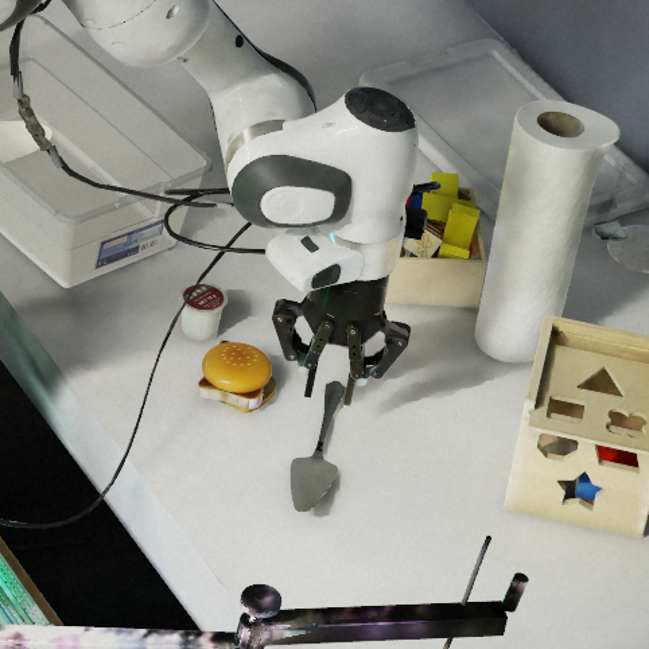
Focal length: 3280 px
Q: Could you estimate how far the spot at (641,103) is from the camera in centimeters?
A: I'd estimate 366 centimeters.
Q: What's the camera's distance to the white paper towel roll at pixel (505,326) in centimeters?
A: About 339 centimeters.
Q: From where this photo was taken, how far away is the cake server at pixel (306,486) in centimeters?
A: It's 321 centimeters away.
